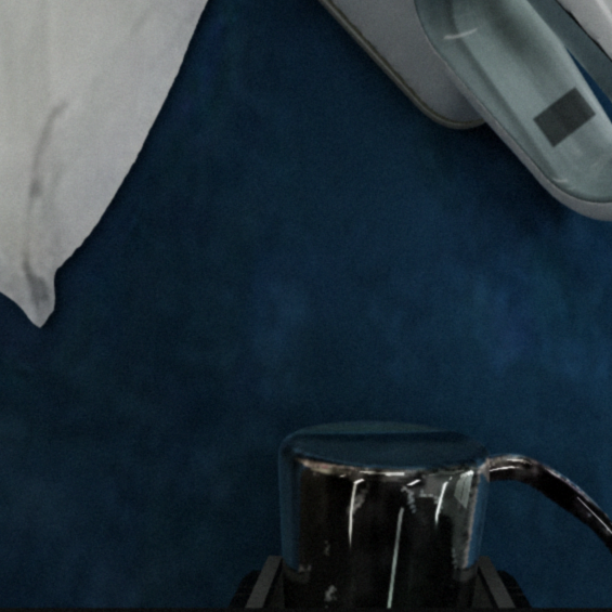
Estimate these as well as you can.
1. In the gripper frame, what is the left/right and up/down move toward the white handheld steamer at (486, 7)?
4.3 centimeters right, 21.9 centimeters up.
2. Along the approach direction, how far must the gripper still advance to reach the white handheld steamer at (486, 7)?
2.7 centimeters.
